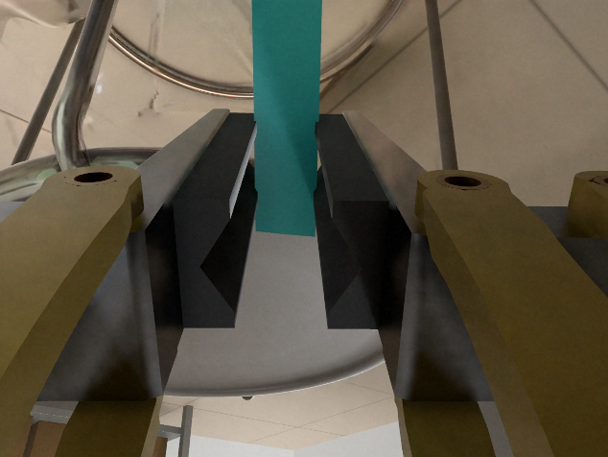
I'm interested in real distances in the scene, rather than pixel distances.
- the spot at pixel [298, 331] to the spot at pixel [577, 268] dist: 12 inches
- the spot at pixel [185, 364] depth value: 15 inches
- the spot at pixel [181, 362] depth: 15 inches
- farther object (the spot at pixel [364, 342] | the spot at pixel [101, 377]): the spot at pixel [364, 342]
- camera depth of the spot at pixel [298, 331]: 13 inches
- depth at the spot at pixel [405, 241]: 2 inches
